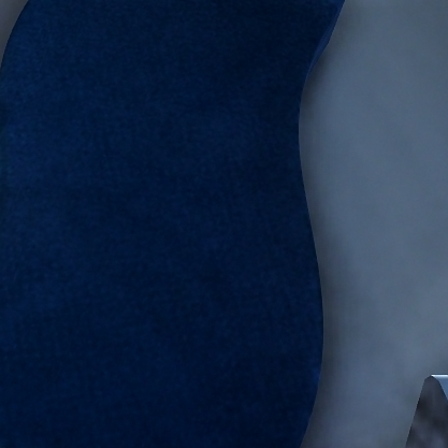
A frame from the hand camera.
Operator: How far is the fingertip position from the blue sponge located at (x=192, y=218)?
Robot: 3.9 centimeters
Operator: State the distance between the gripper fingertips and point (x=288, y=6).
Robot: 9.0 centimeters
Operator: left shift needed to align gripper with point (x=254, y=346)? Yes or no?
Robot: no
